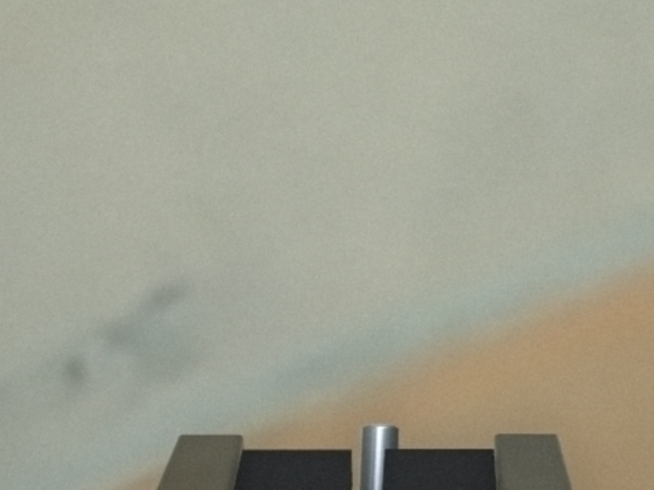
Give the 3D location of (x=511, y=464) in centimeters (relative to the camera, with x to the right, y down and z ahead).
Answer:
(1.2, 1.5, 11.2)

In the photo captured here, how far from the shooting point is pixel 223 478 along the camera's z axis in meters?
0.111

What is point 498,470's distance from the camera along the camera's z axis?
0.367ft

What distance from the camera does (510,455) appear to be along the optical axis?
0.113 metres

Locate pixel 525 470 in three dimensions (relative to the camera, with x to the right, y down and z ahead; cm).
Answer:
(1.3, 1.5, 11.1)

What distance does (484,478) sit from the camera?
112 mm

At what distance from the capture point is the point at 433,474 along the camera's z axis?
11.3 cm

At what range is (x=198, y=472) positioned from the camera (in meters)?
0.112

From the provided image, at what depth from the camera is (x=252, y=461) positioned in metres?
0.115

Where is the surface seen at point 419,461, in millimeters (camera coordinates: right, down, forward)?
(6, 15, 114)

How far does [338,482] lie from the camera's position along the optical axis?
112 mm

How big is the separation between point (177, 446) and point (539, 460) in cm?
2.4

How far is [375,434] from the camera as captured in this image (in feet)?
0.402
